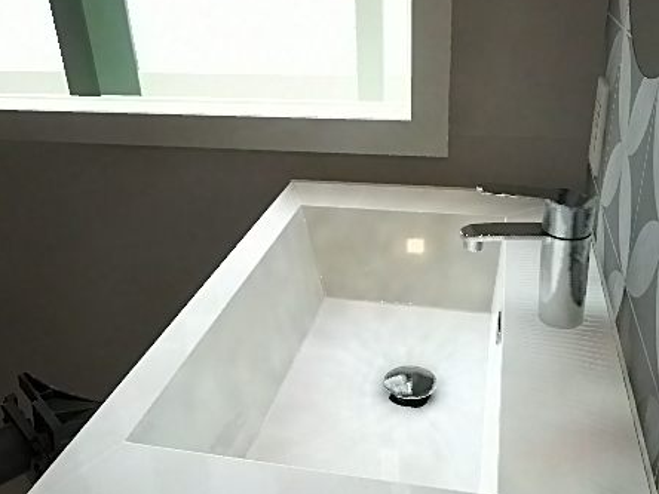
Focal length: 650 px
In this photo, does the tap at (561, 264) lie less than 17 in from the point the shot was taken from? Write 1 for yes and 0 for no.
0

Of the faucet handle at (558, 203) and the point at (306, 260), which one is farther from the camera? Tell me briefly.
the point at (306, 260)

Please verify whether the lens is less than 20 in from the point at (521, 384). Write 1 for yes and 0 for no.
0

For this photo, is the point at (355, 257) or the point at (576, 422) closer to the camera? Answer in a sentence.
The point at (576, 422) is in front.

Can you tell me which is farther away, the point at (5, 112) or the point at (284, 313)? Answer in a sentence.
The point at (5, 112) sits farther back.

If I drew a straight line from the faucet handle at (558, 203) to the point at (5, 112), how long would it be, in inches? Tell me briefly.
roughly 41.5 in

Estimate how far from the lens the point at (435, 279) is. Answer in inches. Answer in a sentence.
It's 39.3 in away.

